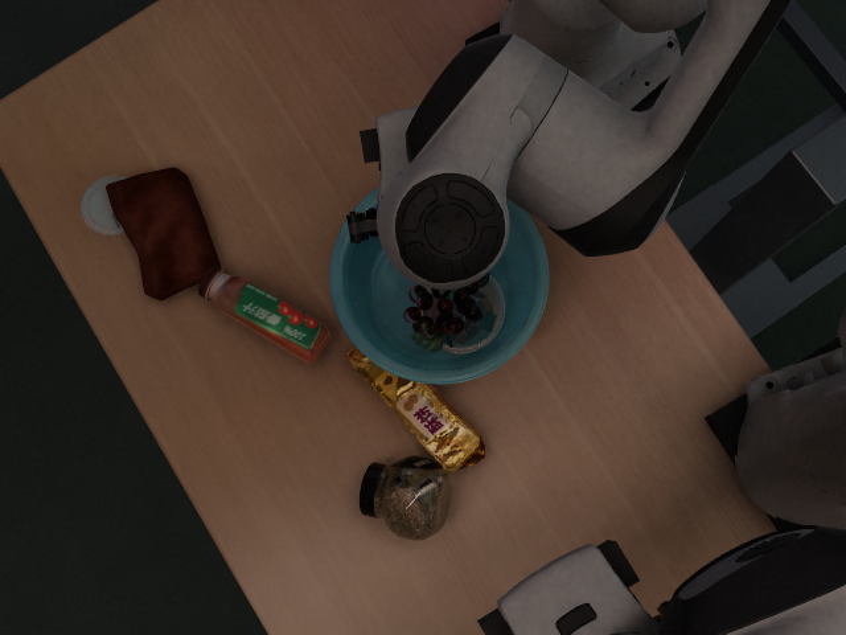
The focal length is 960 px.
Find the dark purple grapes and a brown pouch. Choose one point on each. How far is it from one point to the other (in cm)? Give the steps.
Dark purple grapes: pixel (424, 338), depth ≈ 97.8 cm
Brown pouch: pixel (177, 238), depth ≈ 106.9 cm
Offset across the image ≈ 29.5 cm
Depth offset = 106.9 - 97.8 = 9.1 cm
Total distance = √(offset across the image² + depth offset²) = √(29.5² + 9.1²) = 30.9 cm
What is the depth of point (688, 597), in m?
0.44
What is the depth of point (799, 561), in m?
0.42
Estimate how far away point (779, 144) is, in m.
1.76
